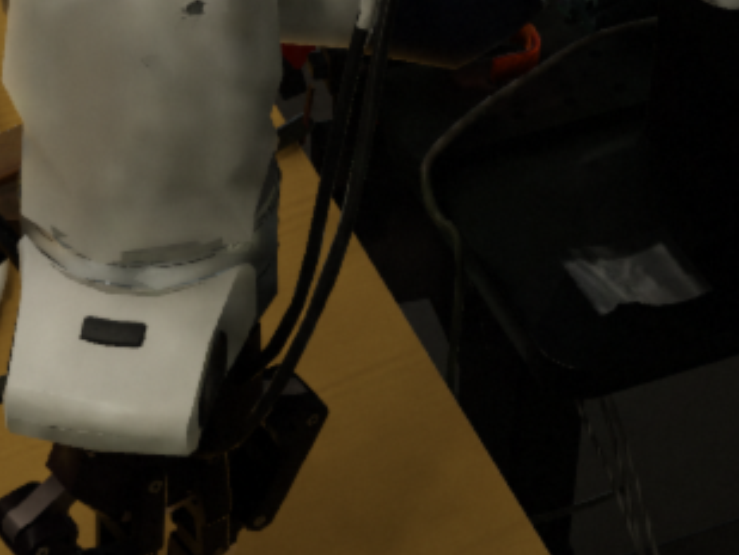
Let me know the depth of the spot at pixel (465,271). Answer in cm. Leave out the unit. 140.1
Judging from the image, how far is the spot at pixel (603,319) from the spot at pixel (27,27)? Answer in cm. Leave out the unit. 44.1
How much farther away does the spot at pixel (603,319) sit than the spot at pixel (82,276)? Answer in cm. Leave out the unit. 32.4
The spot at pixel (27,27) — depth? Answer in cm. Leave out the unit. 97.7
